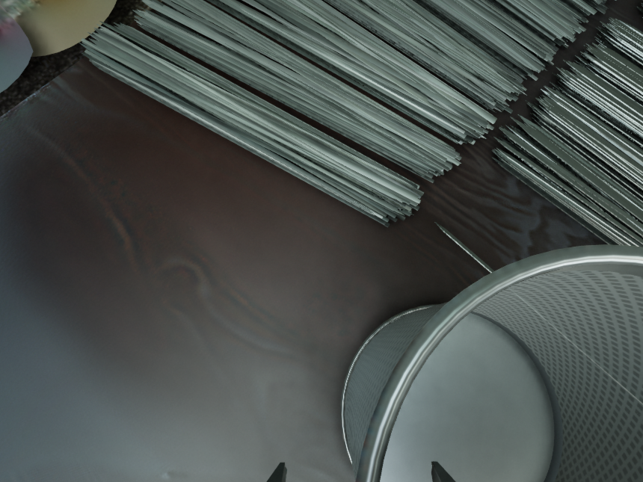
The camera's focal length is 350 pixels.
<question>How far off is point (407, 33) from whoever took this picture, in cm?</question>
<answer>31.1 cm</answer>
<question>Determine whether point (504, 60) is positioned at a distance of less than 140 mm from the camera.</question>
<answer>no</answer>
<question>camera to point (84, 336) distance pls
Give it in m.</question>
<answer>0.260 m</answer>
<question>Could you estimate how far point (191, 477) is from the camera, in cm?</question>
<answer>23.4 cm</answer>
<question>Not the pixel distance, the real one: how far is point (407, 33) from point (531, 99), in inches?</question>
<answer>4.9 in</answer>
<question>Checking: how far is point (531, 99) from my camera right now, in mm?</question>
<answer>308 mm</answer>
